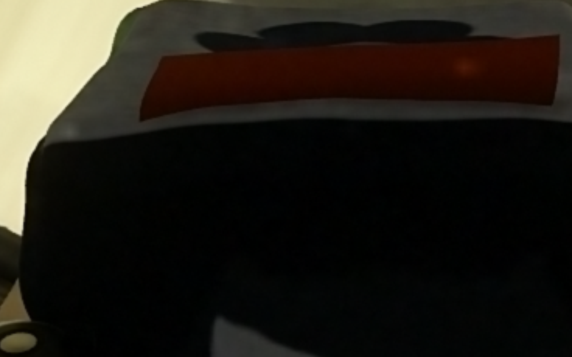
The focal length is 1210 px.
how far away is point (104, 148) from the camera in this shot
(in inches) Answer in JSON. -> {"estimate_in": 5.4}
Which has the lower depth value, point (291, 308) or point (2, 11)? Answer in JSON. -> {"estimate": "point (291, 308)"}
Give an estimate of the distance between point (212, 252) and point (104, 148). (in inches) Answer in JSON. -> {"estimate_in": 0.7}
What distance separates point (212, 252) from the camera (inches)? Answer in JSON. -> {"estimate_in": 5.4}
